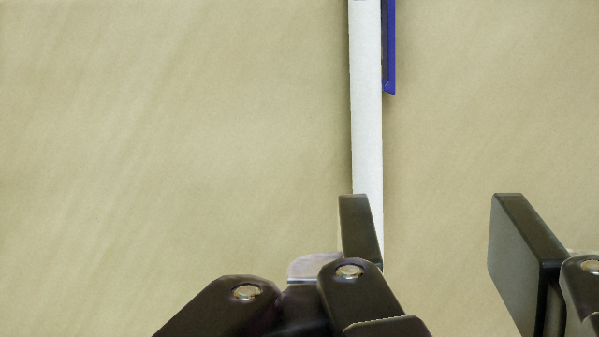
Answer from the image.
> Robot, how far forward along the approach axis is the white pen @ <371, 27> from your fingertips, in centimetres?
6.2 cm
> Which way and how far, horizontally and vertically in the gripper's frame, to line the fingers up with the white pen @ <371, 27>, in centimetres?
left: 0.9 cm and up: 4.0 cm
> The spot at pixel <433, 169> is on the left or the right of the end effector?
right
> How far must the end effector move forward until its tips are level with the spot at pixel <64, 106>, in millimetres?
72 mm
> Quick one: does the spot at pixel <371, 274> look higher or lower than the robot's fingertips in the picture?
lower
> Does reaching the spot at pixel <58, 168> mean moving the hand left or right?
left
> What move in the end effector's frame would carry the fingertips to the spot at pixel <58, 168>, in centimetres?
left: 11.5 cm, down: 1.0 cm and forward: 7.2 cm
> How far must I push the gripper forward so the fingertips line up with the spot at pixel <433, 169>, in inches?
2.8 in
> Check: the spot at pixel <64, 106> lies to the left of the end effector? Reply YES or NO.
YES
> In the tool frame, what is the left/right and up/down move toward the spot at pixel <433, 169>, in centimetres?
right: 1.6 cm and down: 1.1 cm
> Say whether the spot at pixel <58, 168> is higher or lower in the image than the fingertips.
higher
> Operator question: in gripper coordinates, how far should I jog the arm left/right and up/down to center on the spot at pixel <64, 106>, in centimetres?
left: 11.1 cm and up: 1.2 cm
